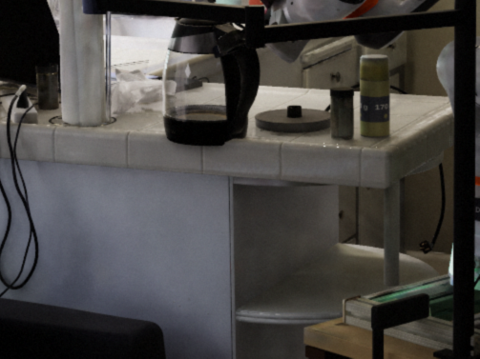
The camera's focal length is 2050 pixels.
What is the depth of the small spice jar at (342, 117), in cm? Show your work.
Physical size: about 7.9 cm
Edges: (342, 98), (342, 140)
Size in the image = 140 - 98 = 42 px
Distance from the camera = focal length * physical size / size in the image = 2050 * 7.9 / 42 = 385.6 cm
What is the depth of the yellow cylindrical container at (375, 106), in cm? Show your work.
Physical size: about 10.6 cm
Edges: (375, 80), (375, 137)
Size in the image = 137 - 80 = 57 px
Distance from the camera = focal length * physical size / size in the image = 2050 * 10.6 / 57 = 381.2 cm
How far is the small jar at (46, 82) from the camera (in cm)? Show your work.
Physical size: about 9.5 cm
Edges: (46, 62), (48, 110)
Size in the image = sqrt((48 - 46)^2 + (110 - 62)^2) = 48 px
Distance from the camera = focal length * physical size / size in the image = 2050 * 9.5 / 48 = 405.7 cm
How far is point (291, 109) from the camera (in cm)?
387.7
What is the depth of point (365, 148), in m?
3.651
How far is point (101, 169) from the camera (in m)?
3.878
